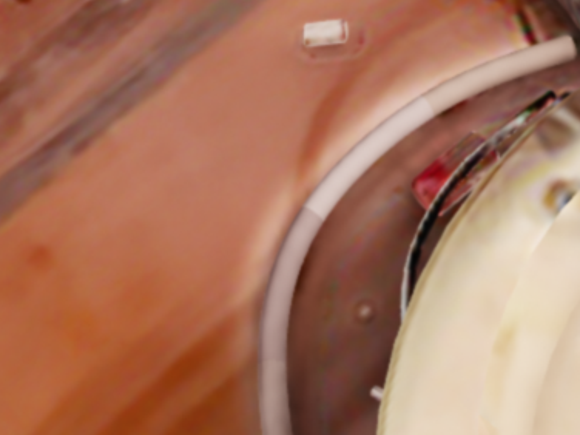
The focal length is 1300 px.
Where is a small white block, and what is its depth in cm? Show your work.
Location: (332, 36)
Opposite edges: (302, 36), (346, 30)
Size in the image = √((346 - 302)² + (36 - 30)²) = 44 px
Physical size ≈ 1.1 cm
Distance from the camera = focal length · physical size / size in the image = 1300 · 1.1 / 44 = 32.5 cm
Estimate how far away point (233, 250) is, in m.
0.282
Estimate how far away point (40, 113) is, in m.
0.318
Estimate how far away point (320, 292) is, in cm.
27.1
